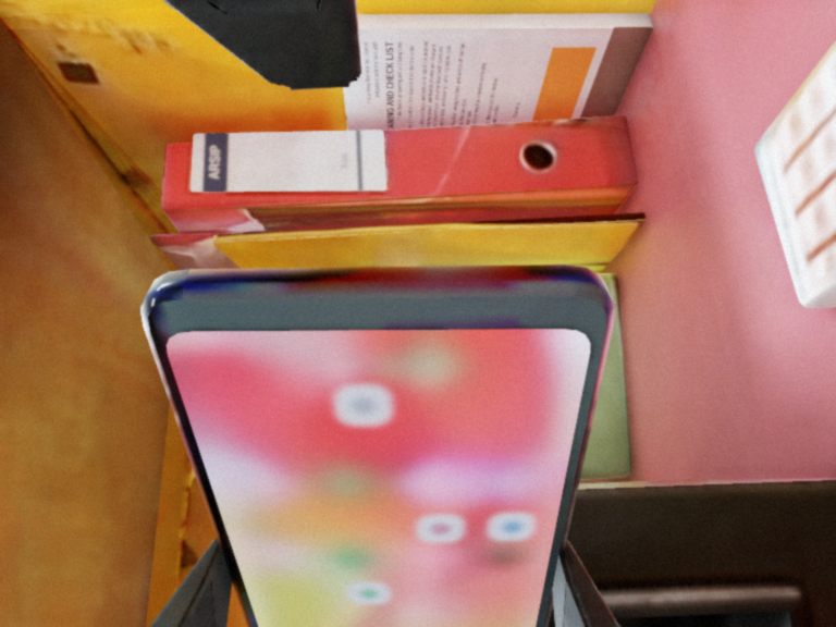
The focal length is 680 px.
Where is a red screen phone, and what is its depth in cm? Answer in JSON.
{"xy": [369, 465], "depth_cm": 12.7}
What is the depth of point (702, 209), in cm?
37.6
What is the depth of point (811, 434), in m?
0.282
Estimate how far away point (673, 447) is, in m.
0.423
